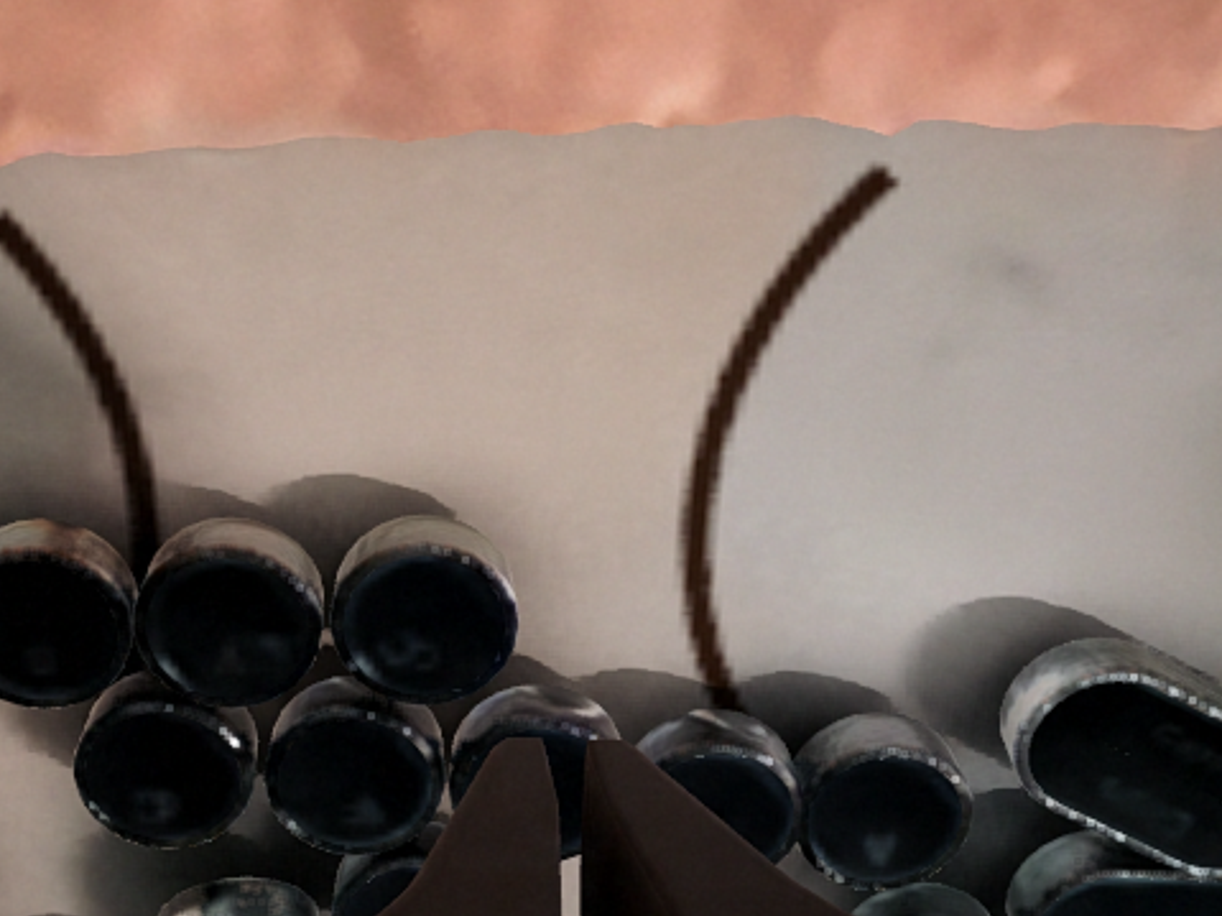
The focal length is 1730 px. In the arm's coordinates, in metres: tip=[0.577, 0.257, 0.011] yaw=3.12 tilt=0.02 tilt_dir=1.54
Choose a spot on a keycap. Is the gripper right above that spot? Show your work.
Keycap: pixel (904, 802)
Spot straight below the gripper: (533, 531)
Error right in the image ≈ 0.035 m
Error up in the image ≈ -0.023 m
Image right, in the arm's axes = (cos(yaw), sin(yaw)) = (cos(3.12), sin(3.12)) = (-1.000, 0.022)
Image up, in the arm's axes = (-sin(yaw), cos(yaw)) = (-0.022, -1.000)
Move = error right × image right + error up × image up = 0.035 × (-1.000, 0.022) + (-0.023) × (-0.022, -1.000) = (-0.034, 0.024) m
Goal = tip + move = (0.577, 0.257) + (-0.034, 0.024) = (0.543, 0.281) m
Length of the move = √((-0.034)² + 0.024²) = 0.042 m
Lined up (within 0.02 m)? 0.042 ≥ 0.02, so no
